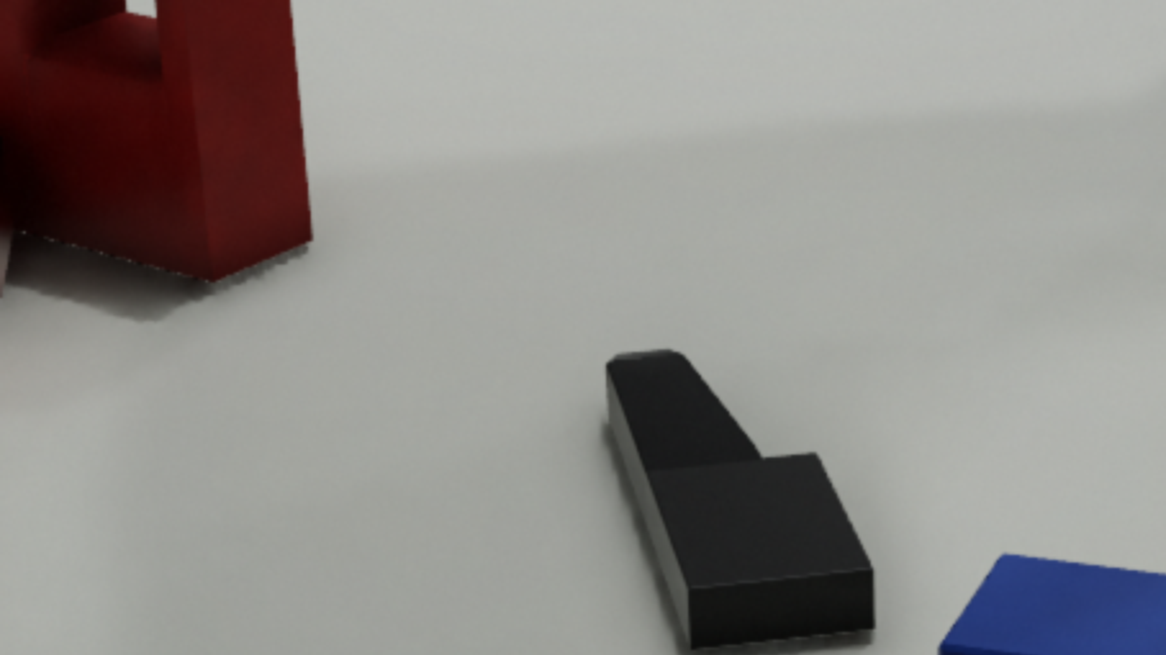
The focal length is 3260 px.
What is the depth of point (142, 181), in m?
0.357
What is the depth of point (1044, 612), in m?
0.176
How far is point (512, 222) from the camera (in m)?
0.374
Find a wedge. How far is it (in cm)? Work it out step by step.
Position in the image: (756, 520)
Endpoints: (647, 526), (822, 465)
Apparent size = sqrt((822 - 647)**2 + (526 - 465)**2) = 185 px
Actual size ~ 1.7 cm
Depth = focal length * actual size / apparent size = 3260 * 1.7 / 185 = 30.0 cm
